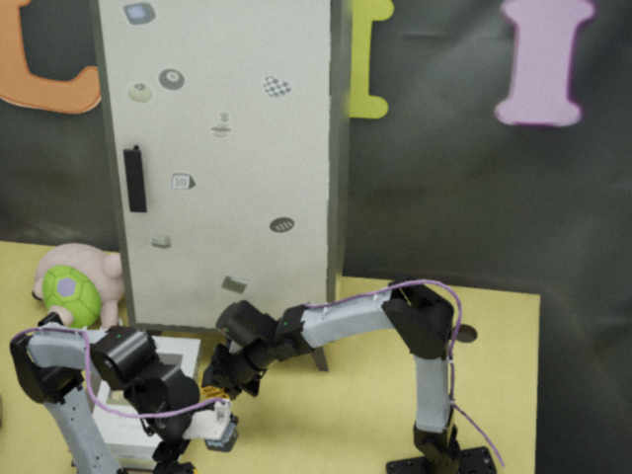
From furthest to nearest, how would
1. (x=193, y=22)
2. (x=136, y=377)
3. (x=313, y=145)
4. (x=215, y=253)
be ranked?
(x=215, y=253)
(x=313, y=145)
(x=193, y=22)
(x=136, y=377)

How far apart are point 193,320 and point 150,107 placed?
51.0cm

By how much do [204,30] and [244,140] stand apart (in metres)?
0.228

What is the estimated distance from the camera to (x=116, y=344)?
2075mm

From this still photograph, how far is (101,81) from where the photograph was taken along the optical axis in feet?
7.587

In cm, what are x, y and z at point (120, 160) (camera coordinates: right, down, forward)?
(-33.9, -13.3, 242.5)

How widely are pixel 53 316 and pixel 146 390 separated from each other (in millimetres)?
277

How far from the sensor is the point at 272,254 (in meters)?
2.543

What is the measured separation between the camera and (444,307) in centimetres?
234.8

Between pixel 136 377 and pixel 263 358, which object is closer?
pixel 136 377

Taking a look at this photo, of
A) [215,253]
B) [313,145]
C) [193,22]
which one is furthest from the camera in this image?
[215,253]

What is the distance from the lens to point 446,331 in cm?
232.7

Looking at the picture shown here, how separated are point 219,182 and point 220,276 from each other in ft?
0.750

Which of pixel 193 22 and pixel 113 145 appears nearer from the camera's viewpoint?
pixel 193 22

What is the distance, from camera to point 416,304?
7.785ft

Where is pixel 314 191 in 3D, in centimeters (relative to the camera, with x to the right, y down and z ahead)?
(-0.3, -8.0, 243.2)

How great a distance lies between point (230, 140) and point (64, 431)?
562 millimetres

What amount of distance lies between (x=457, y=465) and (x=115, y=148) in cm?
84.9

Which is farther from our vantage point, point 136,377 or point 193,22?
point 193,22

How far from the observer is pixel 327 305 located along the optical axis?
2.380 metres

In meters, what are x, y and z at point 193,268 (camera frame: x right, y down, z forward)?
(-0.228, 0.058, 2.585)

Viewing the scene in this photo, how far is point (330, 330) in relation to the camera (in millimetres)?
2382

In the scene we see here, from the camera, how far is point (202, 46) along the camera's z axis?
7.375 ft
